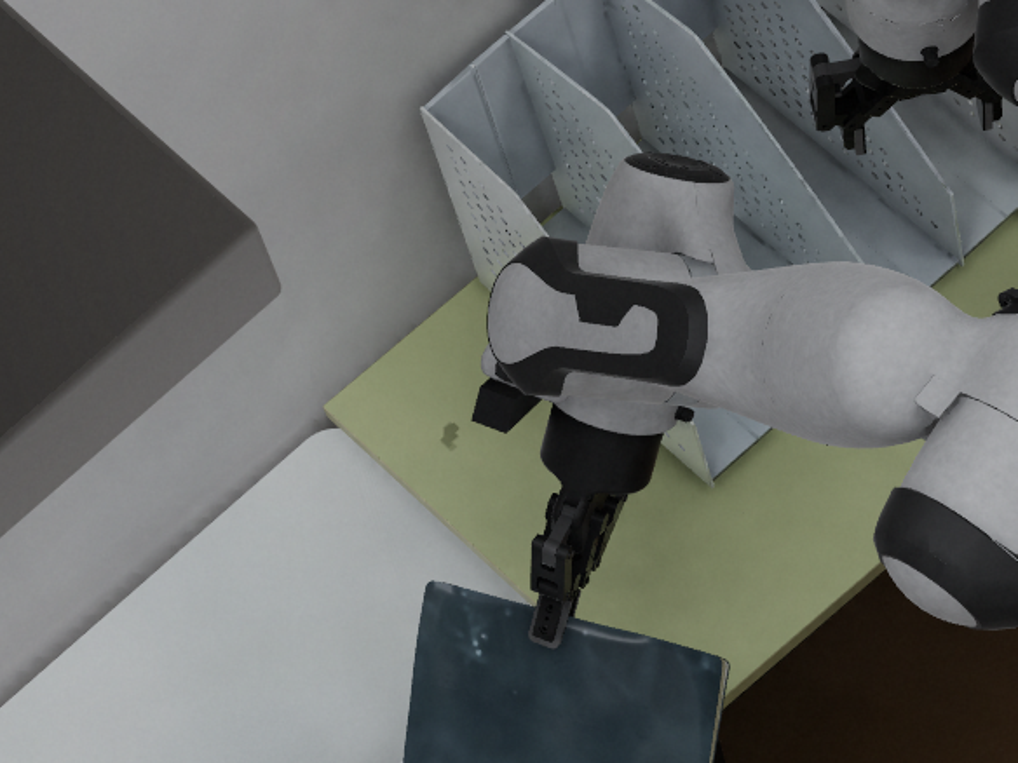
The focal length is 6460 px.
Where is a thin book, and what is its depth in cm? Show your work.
Location: (480, 718)
Edge pixels: (413, 673), (714, 755)
Apparent span = sqrt((714 - 413)**2 + (755 - 673)**2) = 312 px
True span ~ 21.3 cm
Distance = focal length * true span / apparent span = 6460 * 21.3 / 312 = 441.0 cm
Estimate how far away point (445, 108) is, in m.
4.513
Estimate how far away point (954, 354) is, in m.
3.750
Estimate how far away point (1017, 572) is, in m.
3.703
